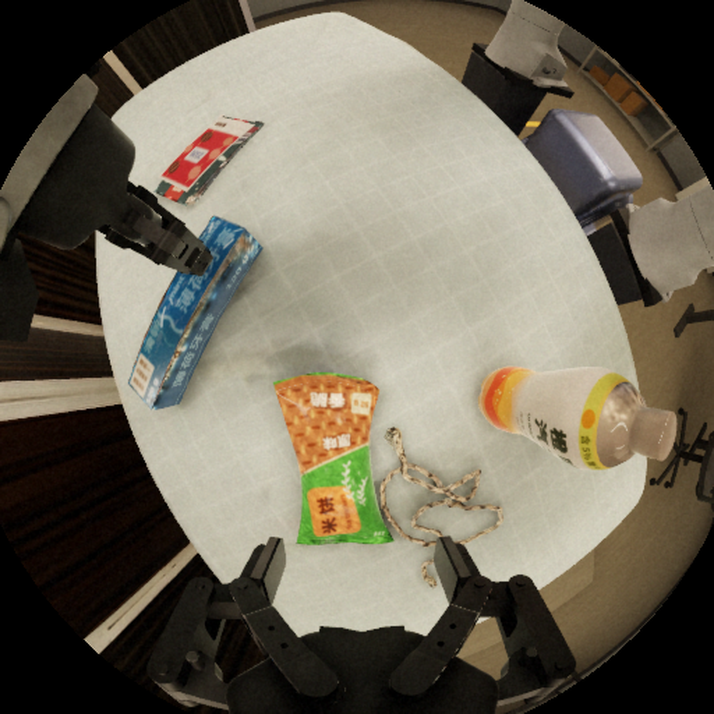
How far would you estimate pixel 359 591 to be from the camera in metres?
0.26

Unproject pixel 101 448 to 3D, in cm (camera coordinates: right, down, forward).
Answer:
(-48.1, 17.2, 32.7)

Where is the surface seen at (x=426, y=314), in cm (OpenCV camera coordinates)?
(7.1, -4.4, 27.1)

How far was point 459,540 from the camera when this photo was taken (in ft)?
0.85

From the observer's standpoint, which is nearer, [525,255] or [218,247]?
[218,247]

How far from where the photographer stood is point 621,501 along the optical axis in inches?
10.09

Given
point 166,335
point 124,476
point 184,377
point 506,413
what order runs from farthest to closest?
point 124,476 → point 184,377 → point 166,335 → point 506,413

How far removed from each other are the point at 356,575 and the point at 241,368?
288mm

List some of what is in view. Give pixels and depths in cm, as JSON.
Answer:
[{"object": "orange drink bottle", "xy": [587, 399], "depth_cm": 11.0}, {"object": "snack bag", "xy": [340, 463], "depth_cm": 22.8}, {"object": "tangled beige rope", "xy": [398, 445], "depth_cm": 26.2}, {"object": "blue long box", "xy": [165, 364], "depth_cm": 22.3}]

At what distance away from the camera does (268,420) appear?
27.1cm

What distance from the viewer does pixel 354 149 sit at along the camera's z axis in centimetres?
27.9

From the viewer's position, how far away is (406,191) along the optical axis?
275mm

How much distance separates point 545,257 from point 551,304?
0.06 m

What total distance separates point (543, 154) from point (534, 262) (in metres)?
0.36

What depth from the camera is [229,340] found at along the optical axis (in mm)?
274

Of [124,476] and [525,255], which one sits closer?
[525,255]

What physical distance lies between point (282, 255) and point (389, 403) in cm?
19.4

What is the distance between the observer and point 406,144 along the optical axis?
27.8cm
